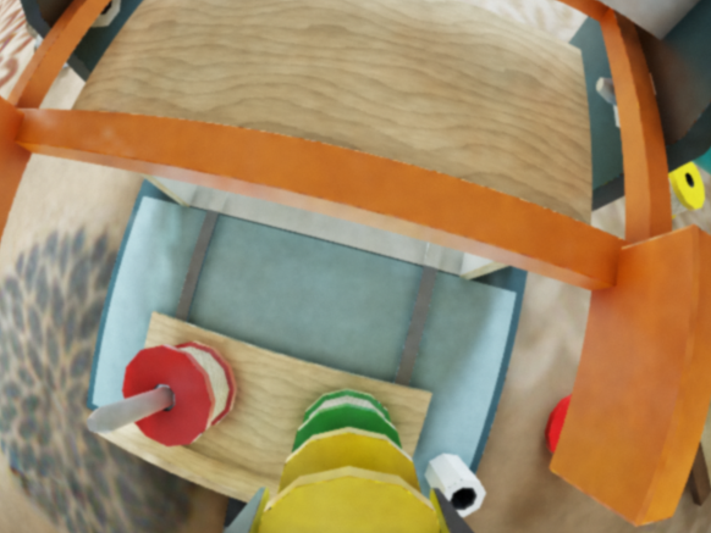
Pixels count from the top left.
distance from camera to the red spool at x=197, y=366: 13.4 cm
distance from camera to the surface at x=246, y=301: 18.4 cm
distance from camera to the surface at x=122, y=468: 17.1 cm
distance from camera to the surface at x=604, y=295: 6.3 cm
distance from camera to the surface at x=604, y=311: 6.2 cm
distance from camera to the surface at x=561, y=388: 18.9 cm
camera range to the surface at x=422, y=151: 8.5 cm
